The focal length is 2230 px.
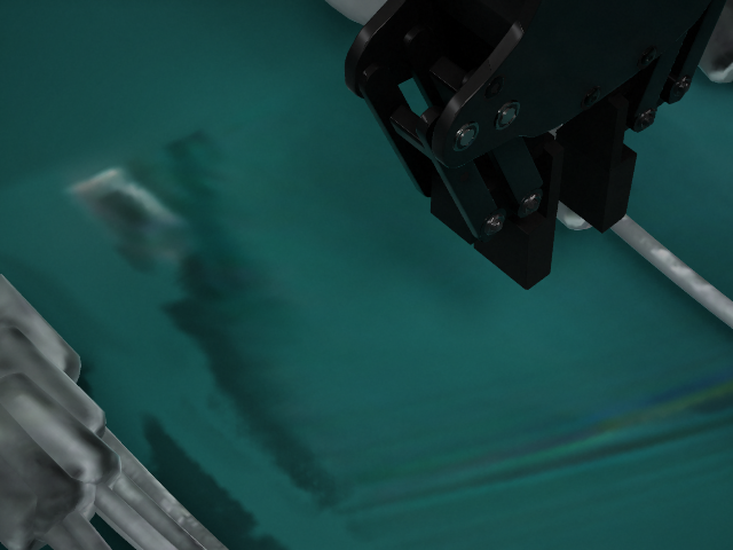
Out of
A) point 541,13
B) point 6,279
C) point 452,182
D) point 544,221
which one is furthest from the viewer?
point 6,279

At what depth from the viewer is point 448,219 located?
1.386 feet

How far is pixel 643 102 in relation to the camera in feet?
1.408

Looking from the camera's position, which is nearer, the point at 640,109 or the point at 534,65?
the point at 534,65

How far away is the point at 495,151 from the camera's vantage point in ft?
1.308

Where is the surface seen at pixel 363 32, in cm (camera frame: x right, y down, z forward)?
(0.0, -4.1, 38.1)

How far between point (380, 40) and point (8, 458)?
12.8cm

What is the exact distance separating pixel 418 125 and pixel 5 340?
5.19 inches

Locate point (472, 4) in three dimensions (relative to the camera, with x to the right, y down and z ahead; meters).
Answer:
(0.018, -0.046, 0.377)

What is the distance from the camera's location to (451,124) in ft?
1.217

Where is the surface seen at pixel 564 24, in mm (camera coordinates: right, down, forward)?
(34, -42, 378)

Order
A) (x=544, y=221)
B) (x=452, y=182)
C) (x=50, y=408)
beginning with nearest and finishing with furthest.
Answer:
1. (x=452, y=182)
2. (x=544, y=221)
3. (x=50, y=408)

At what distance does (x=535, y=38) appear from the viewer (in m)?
0.373

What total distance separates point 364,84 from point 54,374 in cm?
11.9

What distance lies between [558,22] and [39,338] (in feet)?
0.509

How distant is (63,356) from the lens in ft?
1.563

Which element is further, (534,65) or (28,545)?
(28,545)

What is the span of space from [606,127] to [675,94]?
17 millimetres

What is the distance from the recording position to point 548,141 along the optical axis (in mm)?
417

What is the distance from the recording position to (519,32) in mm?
370

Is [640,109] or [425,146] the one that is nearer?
[425,146]

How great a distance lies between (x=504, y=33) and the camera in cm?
37.5
